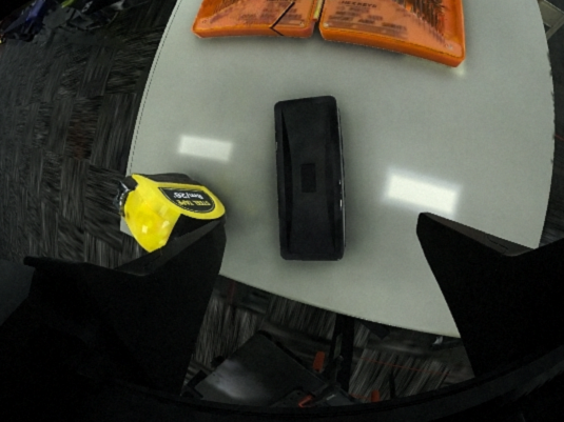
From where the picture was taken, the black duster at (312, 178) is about 18.4 cm away.
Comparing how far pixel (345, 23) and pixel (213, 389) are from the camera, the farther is pixel (213, 389).
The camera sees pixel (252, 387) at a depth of 49.3 cm.
